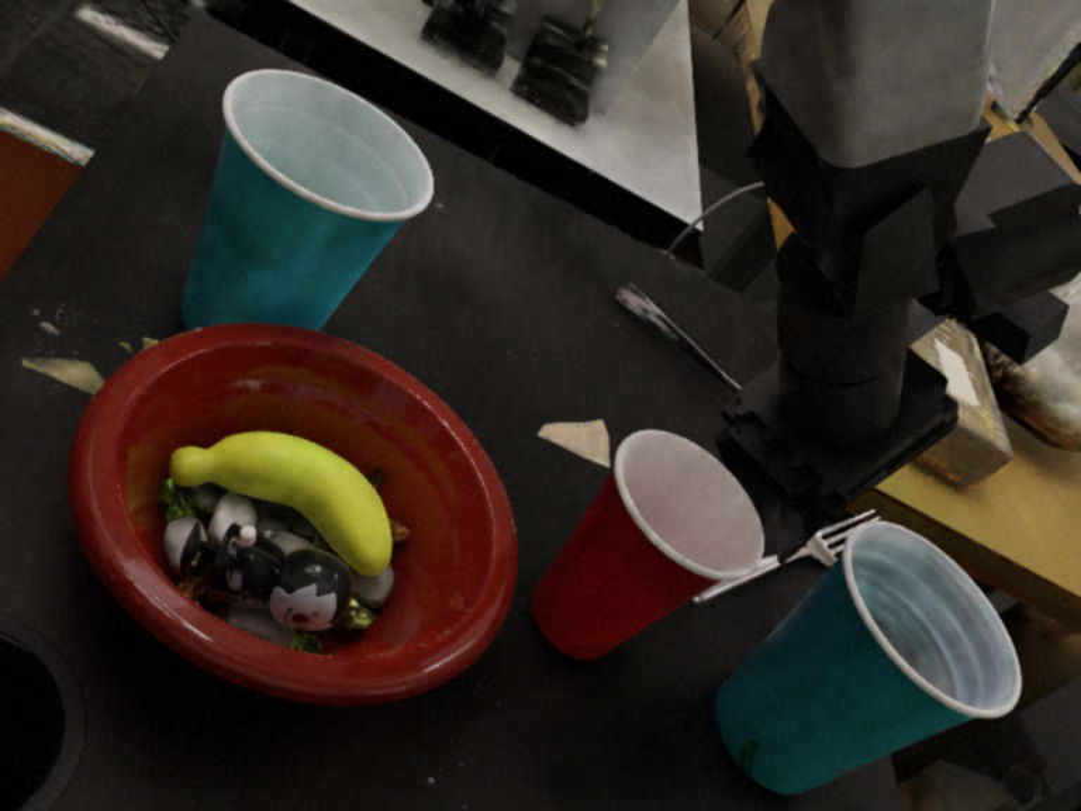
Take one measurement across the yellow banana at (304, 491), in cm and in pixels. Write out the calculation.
Actual span ≈ 8.1 cm
Opposite edges: (211, 446), (391, 534)
Span in the image = √((391 - 211)² + (534 - 446)²) = 200 px
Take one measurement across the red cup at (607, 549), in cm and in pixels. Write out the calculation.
Actual span ≈ 10.8 cm
Opposite edges: (533, 591), (735, 479)
Span in the image = √((735 - 533)² + (591 - 479)²) = 231 px
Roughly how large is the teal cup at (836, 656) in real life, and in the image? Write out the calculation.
Actual span ≈ 13.5 cm
Opposite edges: (715, 703), (986, 598)
Span in the image = √((986 - 715)² + (703 - 598)²) = 291 px
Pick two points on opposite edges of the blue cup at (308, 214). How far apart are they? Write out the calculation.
Actual span ≈ 8.1 cm
Opposite edges: (209, 194), (395, 232)
Span in the image = √((395 - 209)² + (232 - 194)²) = 190 px
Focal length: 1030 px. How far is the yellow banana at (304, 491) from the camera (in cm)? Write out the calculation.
Distance = focal length · actual span / span in the image = 1030 · 8.1 / 200 = 41.7 cm
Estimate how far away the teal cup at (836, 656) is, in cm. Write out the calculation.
Distance = focal length · actual span / span in the image = 1030 · 13.5 / 291 = 47.8 cm
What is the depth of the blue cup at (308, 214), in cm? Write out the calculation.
Distance = focal length · actual span / span in the image = 1030 · 8.1 / 190 = 43.9 cm
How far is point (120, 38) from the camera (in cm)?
192.8
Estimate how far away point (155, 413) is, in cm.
40.4
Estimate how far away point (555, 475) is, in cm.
56.3
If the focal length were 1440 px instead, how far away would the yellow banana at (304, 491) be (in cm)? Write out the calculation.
Distance = focal length · actual span / span in the image = 1440 · 8.1 / 200 = 58.3 cm
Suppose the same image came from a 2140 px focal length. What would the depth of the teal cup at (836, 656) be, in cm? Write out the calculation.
Distance = focal length · actual span / span in the image = 2140 · 13.5 / 291 = 99.3 cm
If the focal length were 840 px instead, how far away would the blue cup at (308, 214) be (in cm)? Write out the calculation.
Distance = focal length · actual span / span in the image = 840 · 8.1 / 190 = 35.8 cm
